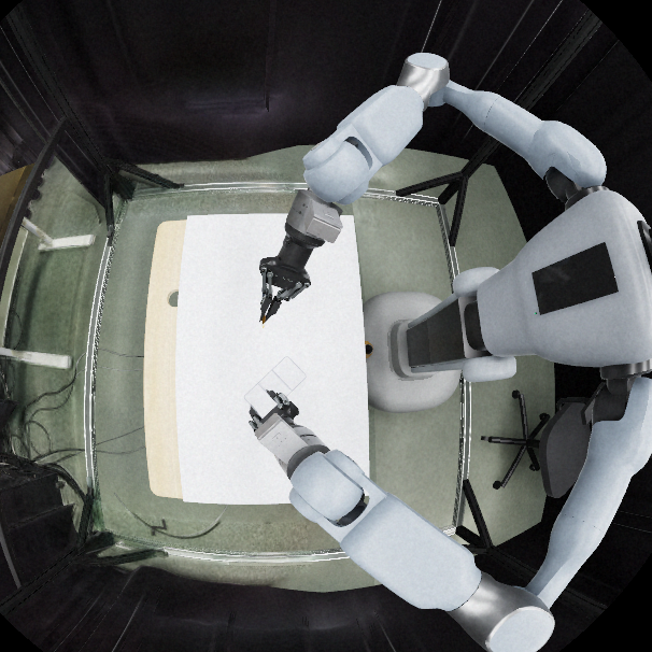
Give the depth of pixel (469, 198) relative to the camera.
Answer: 1838 millimeters
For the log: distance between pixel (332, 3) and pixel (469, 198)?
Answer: 1585 millimeters
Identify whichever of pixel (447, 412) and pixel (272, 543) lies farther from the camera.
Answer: pixel (447, 412)
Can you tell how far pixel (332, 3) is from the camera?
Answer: 716 millimeters
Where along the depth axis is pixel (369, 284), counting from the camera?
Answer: 1546 millimeters
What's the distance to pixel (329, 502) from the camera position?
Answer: 301 millimeters
